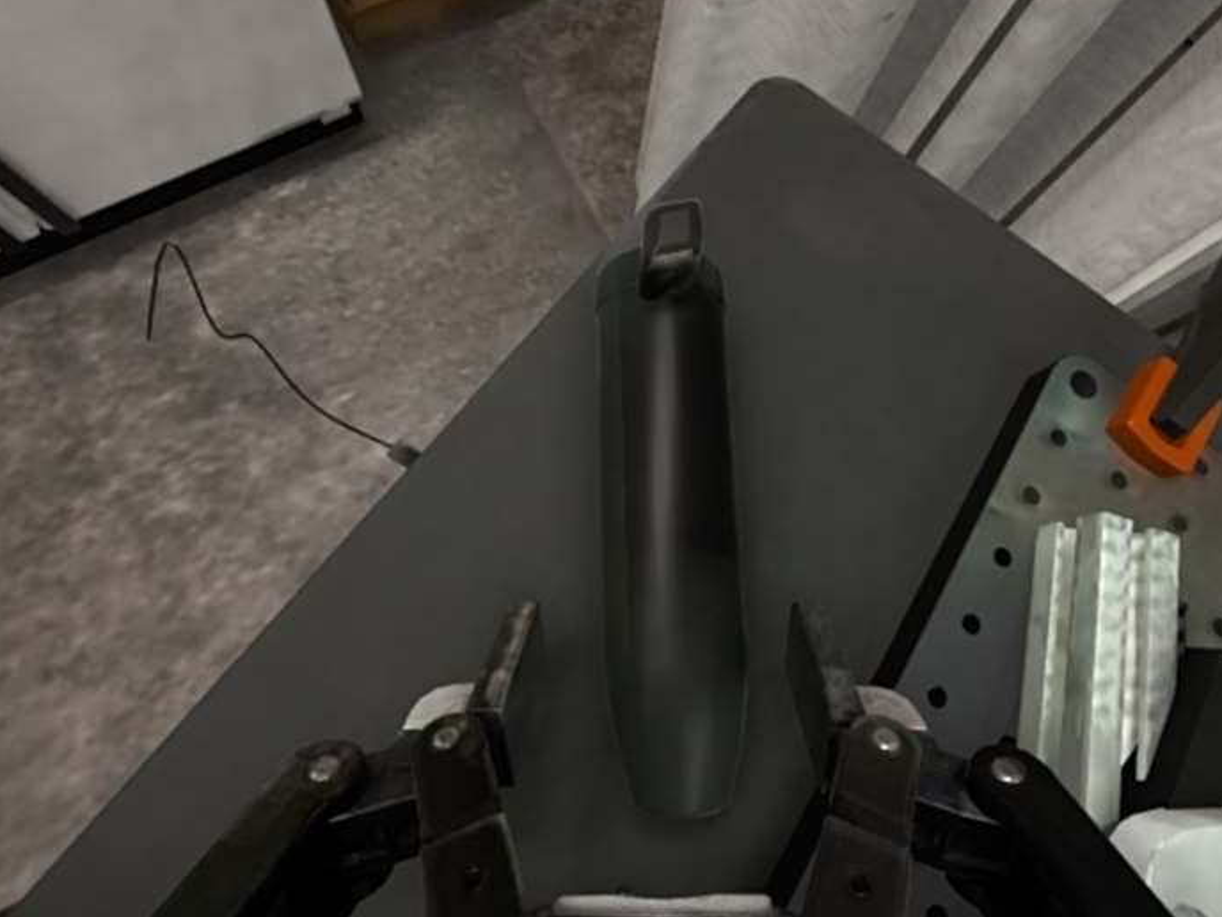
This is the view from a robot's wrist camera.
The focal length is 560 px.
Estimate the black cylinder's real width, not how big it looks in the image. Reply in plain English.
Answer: A grasp on the black cylinder requires a jaw opening of about 3.7 cm.
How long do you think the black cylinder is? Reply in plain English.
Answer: Taking its longest dimension, the black cylinder measures about 14.8 cm.
